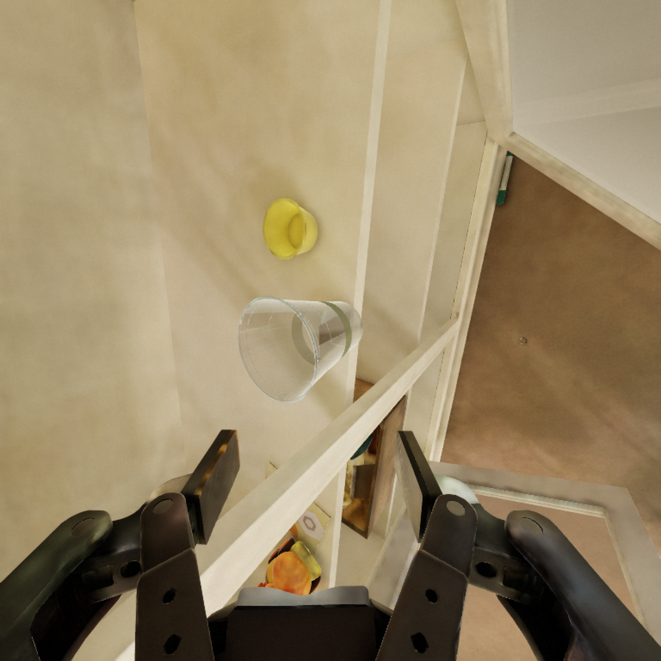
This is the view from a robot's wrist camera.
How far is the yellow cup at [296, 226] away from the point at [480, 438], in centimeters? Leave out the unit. 96.1
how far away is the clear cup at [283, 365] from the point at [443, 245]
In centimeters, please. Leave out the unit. 68.5
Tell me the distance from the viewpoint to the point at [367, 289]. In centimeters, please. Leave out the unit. 59.1
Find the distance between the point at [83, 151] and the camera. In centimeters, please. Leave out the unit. 38.2
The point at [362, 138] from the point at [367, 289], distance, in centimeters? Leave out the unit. 35.6
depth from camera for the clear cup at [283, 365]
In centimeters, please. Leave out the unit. 27.0
